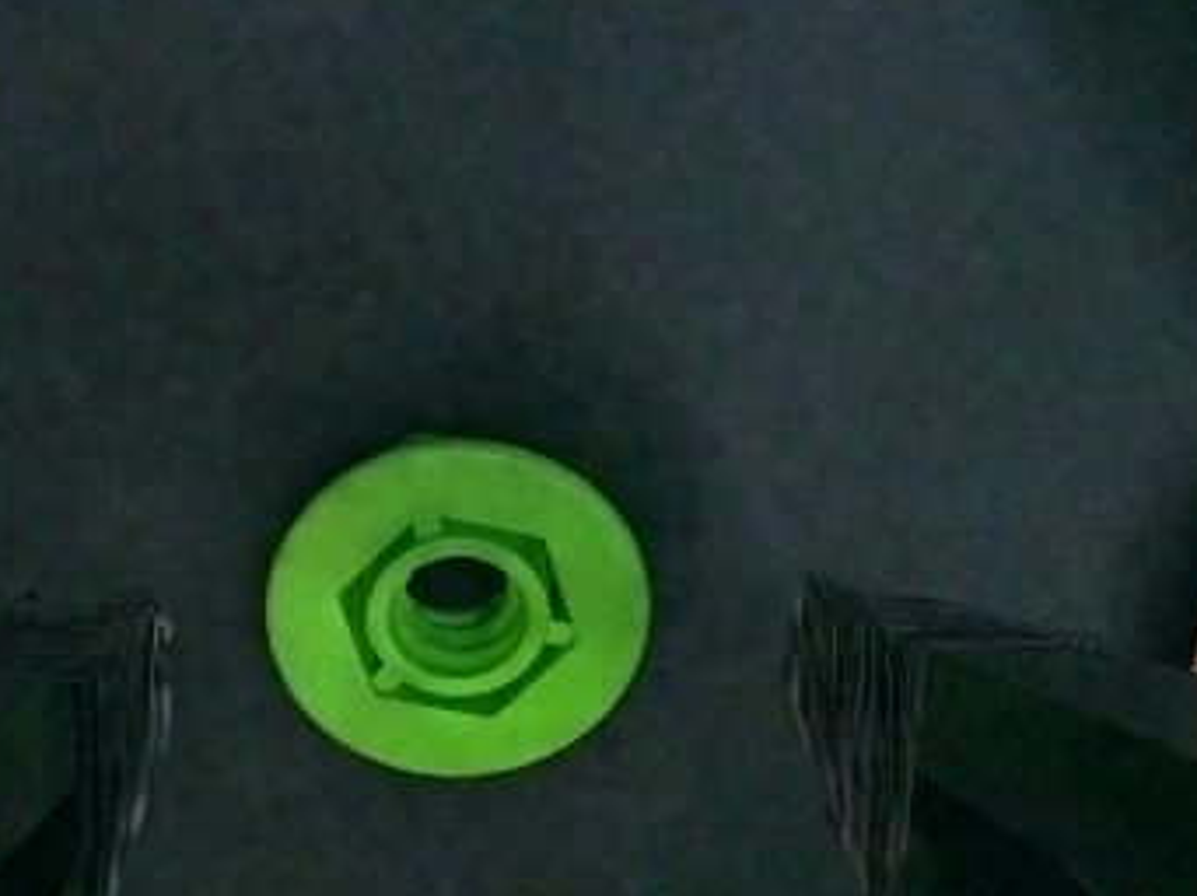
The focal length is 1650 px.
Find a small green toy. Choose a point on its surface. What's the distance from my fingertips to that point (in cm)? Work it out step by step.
Where the fingertips would meet: pixel (480, 624), depth ≈ 14.5 cm
Small green toy: pixel (509, 691), depth ≈ 15.5 cm
Forward = object depth - fingertip depth = 15.5 - 14.5 = 1.0 cm
Right of the fingertips ≈ 0.3 cm
Down from the fingertips ≈ 0.7 cm
Distance = √(forward² + right² + down²) = √(1.0² + 0.3² + 0.7²) = 1.3 cm
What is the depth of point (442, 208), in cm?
14.8
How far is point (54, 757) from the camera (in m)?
0.11
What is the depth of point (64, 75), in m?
0.14
